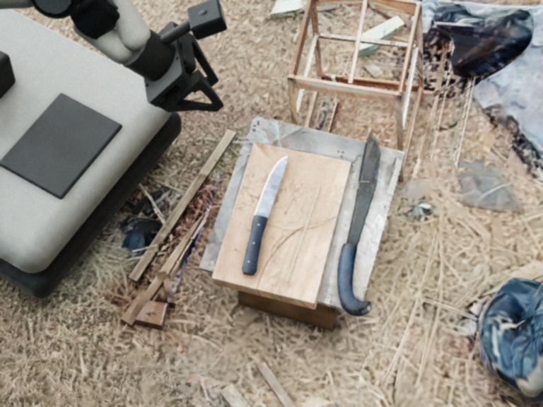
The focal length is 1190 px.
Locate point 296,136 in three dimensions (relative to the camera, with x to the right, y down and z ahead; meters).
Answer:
(0.049, -0.129, 2.297)

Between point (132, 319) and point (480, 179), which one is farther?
point (480, 179)

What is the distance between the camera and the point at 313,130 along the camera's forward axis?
230.0 cm

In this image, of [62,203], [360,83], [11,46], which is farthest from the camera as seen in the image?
[360,83]

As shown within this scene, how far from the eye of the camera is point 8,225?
218.5 centimetres

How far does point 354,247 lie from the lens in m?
2.172

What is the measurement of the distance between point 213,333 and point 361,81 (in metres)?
0.656

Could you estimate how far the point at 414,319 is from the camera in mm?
2329

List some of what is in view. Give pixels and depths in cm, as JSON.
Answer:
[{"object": "wooden block", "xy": [278, 239], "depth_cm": 217.7}, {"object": "wooden strip", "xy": [167, 228], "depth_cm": 241.1}, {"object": "steel knife", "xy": [266, 197], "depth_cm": 220.4}, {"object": "black bag", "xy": [476, 50], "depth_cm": 262.0}, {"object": "wooden slat", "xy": [172, 258], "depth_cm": 237.3}]

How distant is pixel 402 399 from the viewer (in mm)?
2239

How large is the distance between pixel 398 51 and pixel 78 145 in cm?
80.2

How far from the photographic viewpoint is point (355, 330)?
7.589 ft

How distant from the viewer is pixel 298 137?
2296mm

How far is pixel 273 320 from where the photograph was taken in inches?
91.37

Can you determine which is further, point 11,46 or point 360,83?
point 360,83

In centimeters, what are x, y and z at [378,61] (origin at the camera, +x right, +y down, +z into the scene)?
(24.1, -31.9, 266.5)

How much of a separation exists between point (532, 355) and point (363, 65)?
2.676 feet

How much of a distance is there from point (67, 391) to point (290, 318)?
0.450 m
